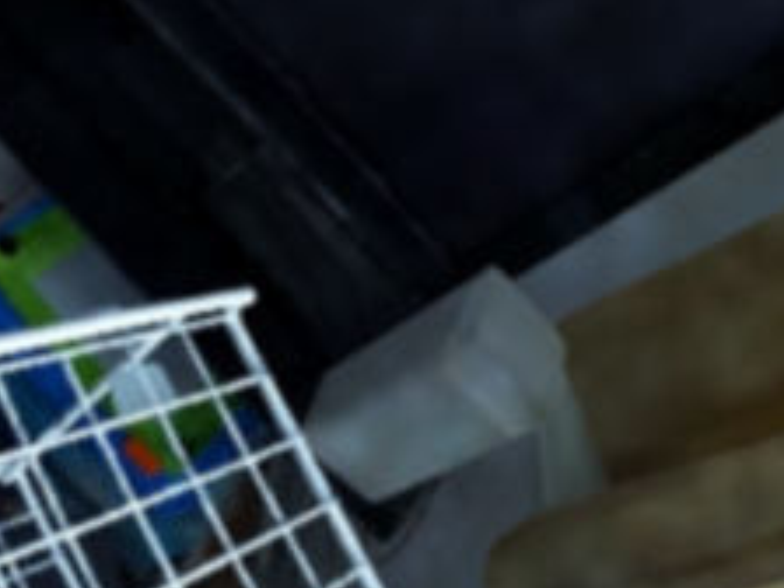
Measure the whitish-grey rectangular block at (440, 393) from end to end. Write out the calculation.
Physical size ≈ 22.0 cm
Edges: (329, 465), (549, 325)
Size in pixels = √((549 - 329)² + (465 - 325)²) = 261 px
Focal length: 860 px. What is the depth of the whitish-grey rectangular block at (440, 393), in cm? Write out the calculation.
Depth = focal length × physical size / size in pixels = 860 × 22.0 / 261 = 72.5 cm
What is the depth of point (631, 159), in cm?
64.5
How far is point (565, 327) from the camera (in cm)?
73.7
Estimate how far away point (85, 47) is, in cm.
74.0
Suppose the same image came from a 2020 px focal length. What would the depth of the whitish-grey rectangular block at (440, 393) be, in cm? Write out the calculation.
Depth = focal length × physical size / size in pixels = 2020 × 22.0 / 261 = 170.3 cm
